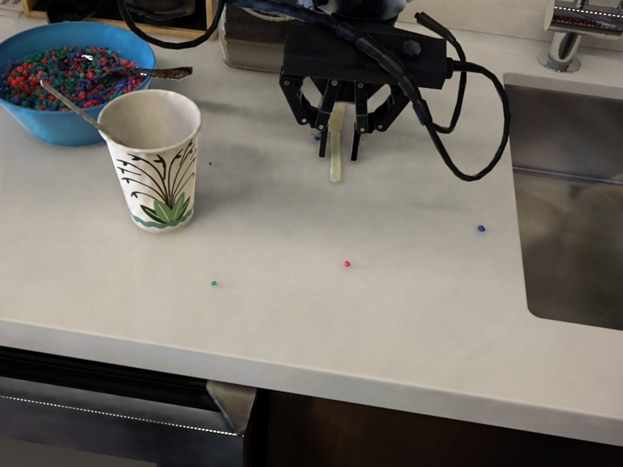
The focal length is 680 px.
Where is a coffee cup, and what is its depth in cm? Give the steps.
Position in the image: (173, 157)
Edges: (138, 90), (188, 221)
Size in the image = √((188 - 138)² + (221 - 90)²) = 140 px
True size ≈ 12.9 cm
Depth = focal length · true size / size in the image = 680 · 12.9 / 140 = 62.7 cm
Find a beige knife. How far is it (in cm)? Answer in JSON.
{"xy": [334, 165], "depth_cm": 72.6}
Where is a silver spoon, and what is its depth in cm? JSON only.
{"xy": [168, 73], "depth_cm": 69.4}
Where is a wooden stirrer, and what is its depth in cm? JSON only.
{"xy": [59, 96], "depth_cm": 49.8}
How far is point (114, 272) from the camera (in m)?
0.609
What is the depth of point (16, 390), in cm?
57.8
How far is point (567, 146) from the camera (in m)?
0.960
